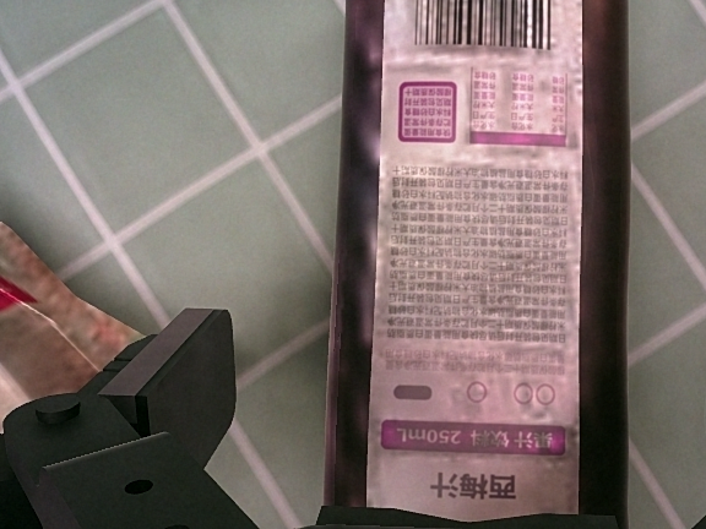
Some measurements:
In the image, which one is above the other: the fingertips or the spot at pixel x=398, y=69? The spot at pixel x=398, y=69
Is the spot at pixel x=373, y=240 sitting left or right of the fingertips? Left
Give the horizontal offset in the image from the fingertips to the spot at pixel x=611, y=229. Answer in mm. Right 28 mm
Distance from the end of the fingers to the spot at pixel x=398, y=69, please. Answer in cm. 6 cm
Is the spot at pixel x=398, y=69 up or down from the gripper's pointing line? Up
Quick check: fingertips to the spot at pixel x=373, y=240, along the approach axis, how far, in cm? 2 cm
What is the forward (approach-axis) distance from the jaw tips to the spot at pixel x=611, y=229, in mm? 22 mm
